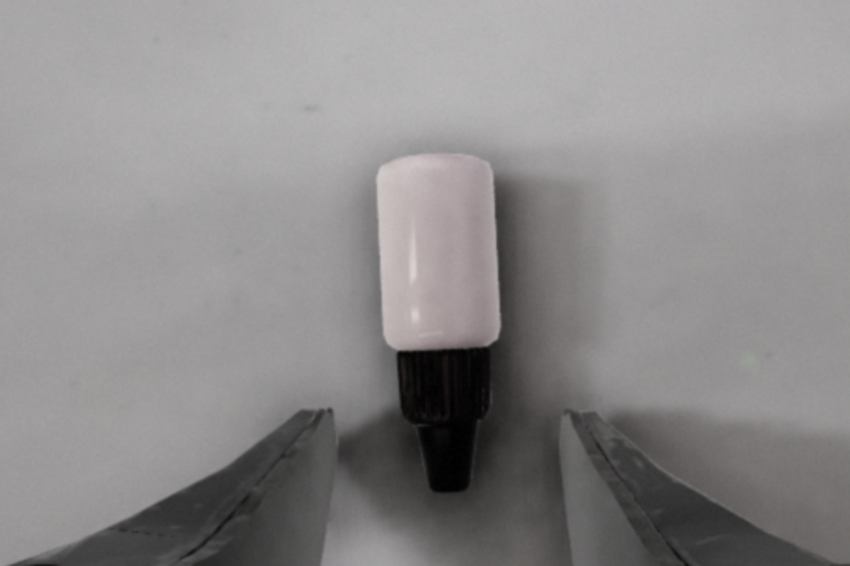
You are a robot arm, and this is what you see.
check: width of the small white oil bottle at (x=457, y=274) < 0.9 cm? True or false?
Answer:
false
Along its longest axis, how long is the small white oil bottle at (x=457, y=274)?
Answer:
approx. 3.1 cm
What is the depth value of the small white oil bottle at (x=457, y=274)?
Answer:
approx. 13.4 cm
